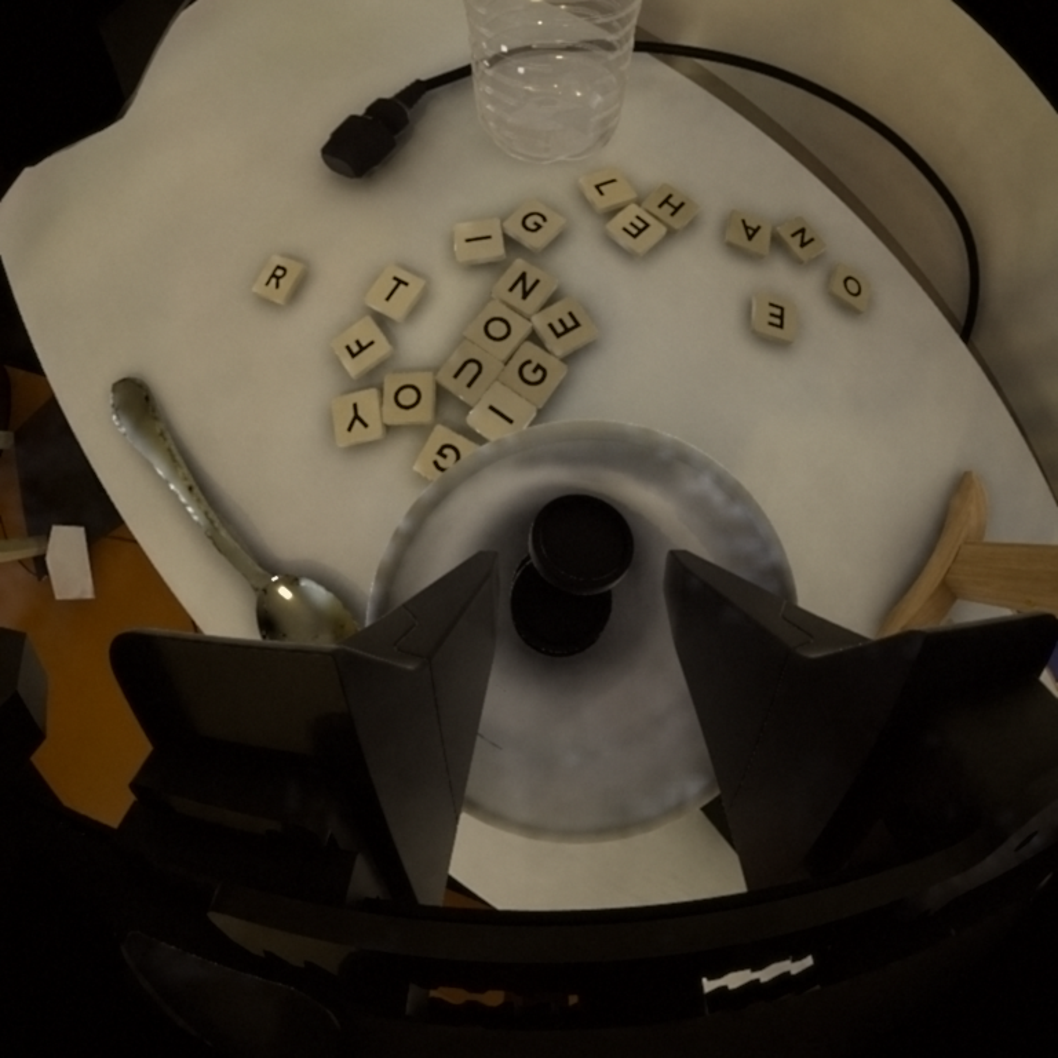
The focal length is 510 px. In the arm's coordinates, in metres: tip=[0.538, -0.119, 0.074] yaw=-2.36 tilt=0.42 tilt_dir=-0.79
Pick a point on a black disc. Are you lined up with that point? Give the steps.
Black disc: at (594, 555)
Going straight down, the gripper lands at: (570, 561)
Offset right in the image ≈ 0.008 m
Offset up in the image ≈ 0.001 m
Image right, in the arm's axes = (cos(yaw), sin(yaw)) = (cos(-2.36), sin(-2.36)) = (-0.710, -0.704)
Image up, in the arm's axes = (-sin(yaw), cos(yaw)) = (0.704, -0.710)
Move = offset right × image right + offset up × image up = 0.008 × (-0.710, -0.704) + 0.001 × (0.704, -0.710) = (-0.005, -0.006) m
Target = tip + move = (0.538, -0.119) + (-0.005, -0.006) = (0.533, -0.125) m
Distance to move = √((-0.005)² + (-0.006)²) = 0.008 m
Lined up (within 0.02 m)? 0.008 < 0.02, so yes
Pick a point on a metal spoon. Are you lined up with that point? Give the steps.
Metal spoon: at (301, 613)
Going straight down, the gripper lands at: (570, 561)
Offset right in the image ≈ -0.102 m
Offset up in the image ≈ -0.024 m
Image right, in the arm's axes = (cos(yaw), sin(yaw)) = (cos(-2.36), sin(-2.36)) = (-0.710, -0.704)
Image up, in the arm's axes = (-sin(yaw), cos(yaw)) = (0.704, -0.710)
Move = offset right × image right + offset up × image up = -0.102 × (-0.710, -0.704) + (-0.024) × (0.704, -0.710) = (0.056, 0.089) m
Target = tip + move = (0.538, -0.119) + (0.056, 0.089) = (0.594, -0.030) m
Distance to move = √(0.056² + 0.089²) = 0.105 m
Lined up (within 0.02 m)? 0.105 ≥ 0.02, so no
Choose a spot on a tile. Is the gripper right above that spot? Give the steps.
Tile: at (484, 239)
Going straight down, the gripper lands at: (570, 561)
Offset right in the image ≈ -0.031 m
Offset up in the image ≈ 0.125 m
Image right, in the arm's axes = (cos(yaw), sin(yaw)) = (cos(-2.36), sin(-2.36)) = (-0.710, -0.704)
Image up, in the arm's axes = (-sin(yaw), cos(yaw)) = (0.704, -0.710)
Move = offset right × image right + offset up × image up = -0.031 × (-0.710, -0.704) + 0.125 × (0.704, -0.710) = (0.110, -0.067) m
Target = tip + move = (0.538, -0.119) + (0.110, -0.067) = (0.648, -0.186) m
Distance to move = √(0.110² + (-0.067)²) = 0.129 m
Lined up (within 0.02 m)? 0.129 ≥ 0.02, so no
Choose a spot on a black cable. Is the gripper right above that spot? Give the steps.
Black cable: at (790, 80)
Going straight down, the gripper lands at: (570, 561)
Offset right in the image ≈ 0.105 m
Offset up in the image ≈ 0.212 m
Image right, in the arm's axes = (cos(yaw), sin(yaw)) = (cos(-2.36), sin(-2.36)) = (-0.710, -0.704)
Image up, in the arm's axes = (-sin(yaw), cos(yaw)) = (0.704, -0.710)
Move = offset right × image right + offset up × image up = 0.105 × (-0.710, -0.704) + 0.212 × (0.704, -0.710) = (0.075, -0.224) m
Target = tip + move = (0.538, -0.119) + (0.075, -0.224) = (0.613, -0.343) m
Distance to move = √(0.075² + (-0.224)²) = 0.236 m
Lined up (within 0.02 m)? 0.236 ≥ 0.02, so no
